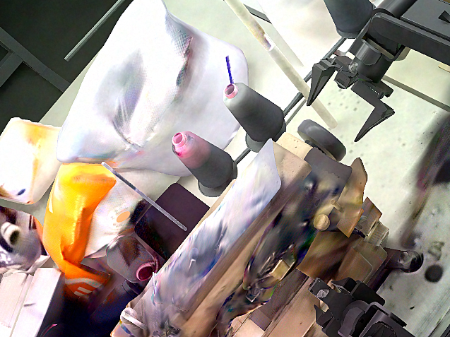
**Question:** For the grey thread cone @ (140, 265), is its width over 0.036 m? (Y/N)
**Answer:** Y

**Question:** Does the thread cone @ (256, 117) stretch wider than 0.2 m? (Y/N)
**Answer:** N

**Question:** Give me the direct distance from the grey thread cone @ (140, 265) to the thread cone @ (256, 117). (in m) Leave out the unit.
**Answer:** 0.43

**Question:** Measure the grey thread cone @ (140, 265) for me, longest side. (in m) Leave out the unit.
**Answer:** 0.11

